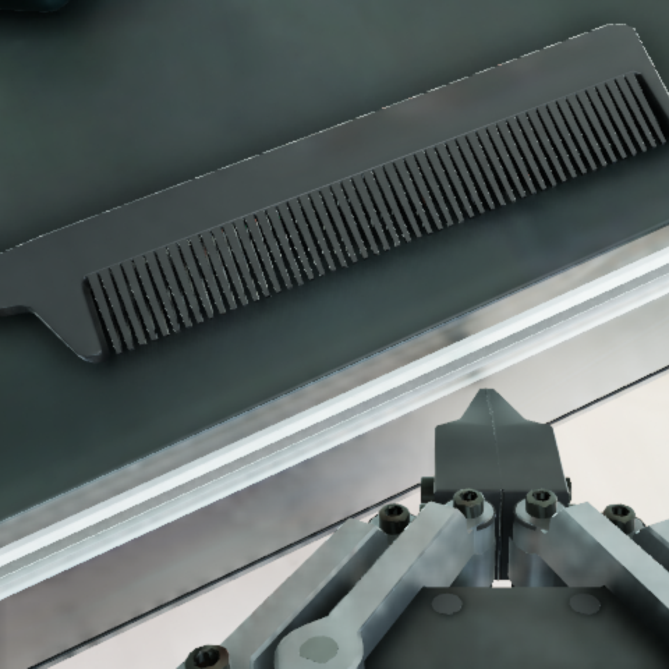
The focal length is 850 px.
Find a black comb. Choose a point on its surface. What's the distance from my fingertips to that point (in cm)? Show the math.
Where the fingertips would meet: pixel (485, 387), depth ≈ 21.5 cm
Black comb: pixel (574, 82), depth ≈ 16.1 cm
Forward = object depth - fingertip depth = 16.1 - 21.5 = -5.4 cm
Right of the fingertips ≈ 1.4 cm
Down from the fingertips ≈ -6.1 cm
Total distance = √(forward² + right² + down²) = √((-5.4)² + 1.4² + (-6.1)²) = 8.3 cm
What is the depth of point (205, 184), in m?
0.15
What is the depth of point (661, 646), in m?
0.12
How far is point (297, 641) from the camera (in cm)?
10.7
